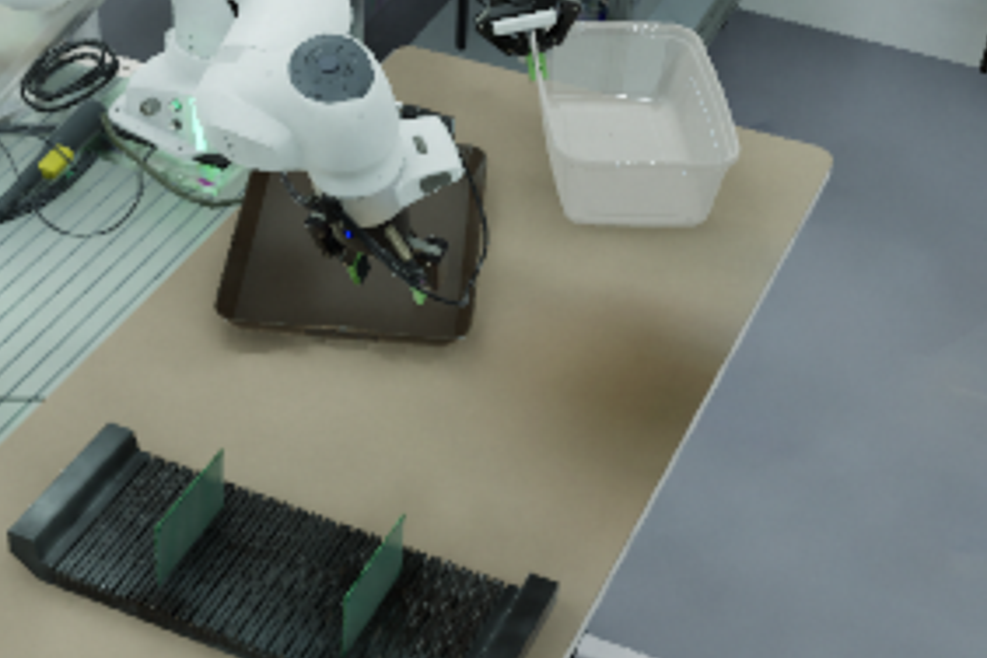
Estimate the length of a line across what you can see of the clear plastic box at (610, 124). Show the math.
Physical span ≈ 23.4 cm
Edge pixels: (542, 124), (735, 124)
Apparent span = 735 - 542 = 193 px
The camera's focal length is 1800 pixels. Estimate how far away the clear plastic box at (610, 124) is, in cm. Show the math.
Distance from the camera = focal length × physical span / apparent span = 1800 × 23.4 / 193 = 218.2 cm
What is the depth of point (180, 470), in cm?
177.0
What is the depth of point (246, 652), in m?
1.611
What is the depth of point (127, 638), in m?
1.636
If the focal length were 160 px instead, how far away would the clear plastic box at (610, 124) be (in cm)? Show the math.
Distance from the camera = focal length × physical span / apparent span = 160 × 23.4 / 193 = 19.4 cm
